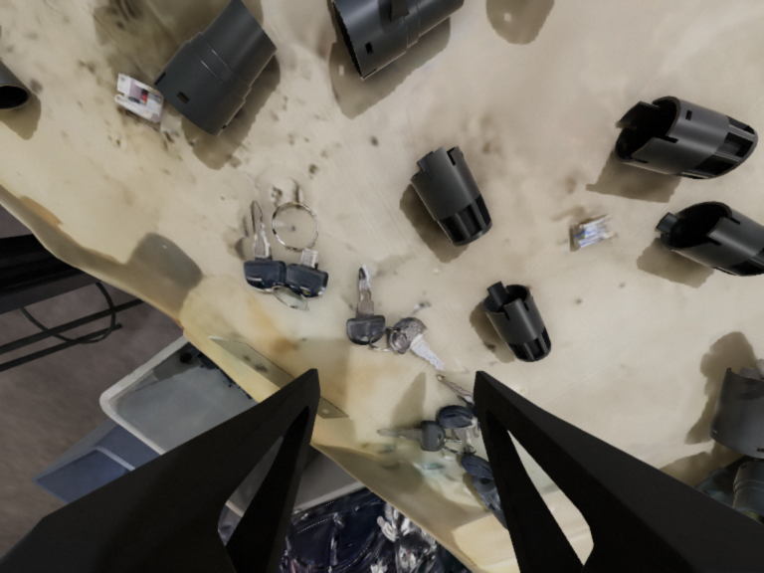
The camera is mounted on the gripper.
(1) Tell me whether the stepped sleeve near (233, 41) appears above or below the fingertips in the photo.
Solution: The stepped sleeve near (233, 41) appears above the fingertips in the photo.
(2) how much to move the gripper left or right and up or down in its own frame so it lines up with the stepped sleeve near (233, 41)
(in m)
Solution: Move 0.062 m left and 0.128 m up.
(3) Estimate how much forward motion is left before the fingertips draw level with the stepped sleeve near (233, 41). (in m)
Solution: Estimated 0.031 m.
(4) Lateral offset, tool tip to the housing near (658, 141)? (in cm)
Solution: Looks like 10.1 cm right.
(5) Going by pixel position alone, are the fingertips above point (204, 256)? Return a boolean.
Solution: False.
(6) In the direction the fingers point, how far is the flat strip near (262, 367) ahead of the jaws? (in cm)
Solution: Something like 4.9 cm.
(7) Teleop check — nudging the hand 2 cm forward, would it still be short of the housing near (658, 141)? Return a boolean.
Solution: True
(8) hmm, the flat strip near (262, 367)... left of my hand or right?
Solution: Left, no doubt.
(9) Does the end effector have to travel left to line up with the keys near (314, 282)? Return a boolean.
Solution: True
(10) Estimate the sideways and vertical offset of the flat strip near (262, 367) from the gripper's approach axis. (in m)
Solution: Move 0.089 m left and 0.036 m down.
